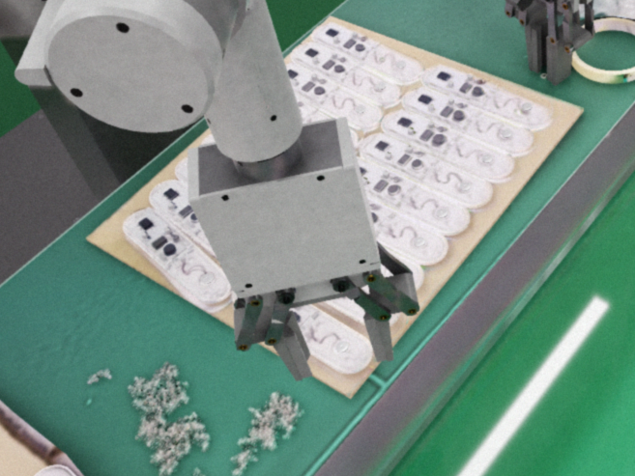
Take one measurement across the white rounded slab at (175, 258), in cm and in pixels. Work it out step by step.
Real size ≈ 3.7 cm
Opposite edges: (165, 270), (193, 239)
Size in pixels = sqrt((193 - 165)^2 + (270 - 239)^2) = 42 px
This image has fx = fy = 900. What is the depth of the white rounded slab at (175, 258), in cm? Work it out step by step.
Distance from the camera = focal length * real size / size in pixels = 900 * 3.7 / 42 = 79.3 cm
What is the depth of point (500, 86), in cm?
90.2
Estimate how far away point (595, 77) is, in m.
0.91
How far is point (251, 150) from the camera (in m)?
0.45
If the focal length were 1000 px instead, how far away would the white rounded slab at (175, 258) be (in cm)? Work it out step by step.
Distance from the camera = focal length * real size / size in pixels = 1000 * 3.7 / 42 = 88.1 cm
